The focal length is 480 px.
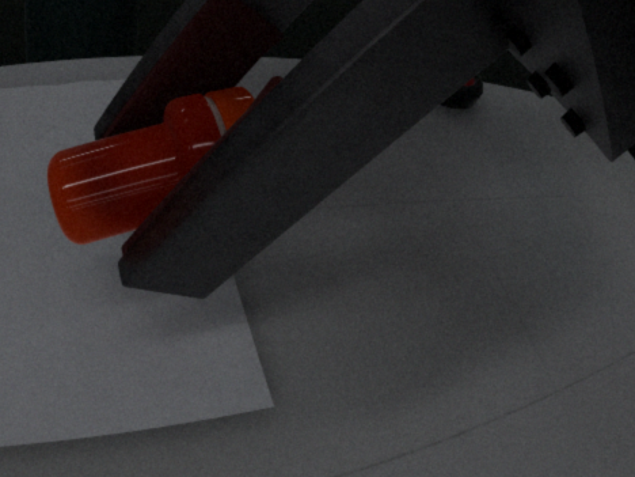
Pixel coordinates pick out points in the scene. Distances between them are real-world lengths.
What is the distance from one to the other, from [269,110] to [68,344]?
0.090m

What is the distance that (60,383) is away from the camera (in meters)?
0.104

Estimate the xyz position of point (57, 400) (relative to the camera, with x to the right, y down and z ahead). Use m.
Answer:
(-0.064, 0.040, 0.102)

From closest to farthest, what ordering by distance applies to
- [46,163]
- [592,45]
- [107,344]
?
[592,45] < [107,344] < [46,163]

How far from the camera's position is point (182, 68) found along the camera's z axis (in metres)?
0.082

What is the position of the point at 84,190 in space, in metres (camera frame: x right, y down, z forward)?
(-0.037, -0.008, 0.071)

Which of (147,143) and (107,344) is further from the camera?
(107,344)

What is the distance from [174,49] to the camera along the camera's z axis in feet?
0.259

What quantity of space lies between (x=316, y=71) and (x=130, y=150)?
0.037 m

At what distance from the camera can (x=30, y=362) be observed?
0.105 m

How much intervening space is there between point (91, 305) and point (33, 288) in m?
0.018

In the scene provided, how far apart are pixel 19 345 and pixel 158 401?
41 mm

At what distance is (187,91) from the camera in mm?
88

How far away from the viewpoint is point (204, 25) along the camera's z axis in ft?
0.253

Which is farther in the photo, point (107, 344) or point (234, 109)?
point (107, 344)

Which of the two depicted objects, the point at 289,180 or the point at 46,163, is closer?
the point at 289,180

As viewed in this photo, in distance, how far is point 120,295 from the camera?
0.413 feet

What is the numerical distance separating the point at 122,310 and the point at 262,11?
0.284 feet

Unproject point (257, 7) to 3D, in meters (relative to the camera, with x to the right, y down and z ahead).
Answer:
(-0.010, -0.043, 0.081)

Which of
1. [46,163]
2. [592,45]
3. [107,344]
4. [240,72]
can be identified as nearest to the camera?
[592,45]

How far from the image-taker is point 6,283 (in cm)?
11.5

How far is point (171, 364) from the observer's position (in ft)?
0.389

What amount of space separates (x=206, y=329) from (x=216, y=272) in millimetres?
55
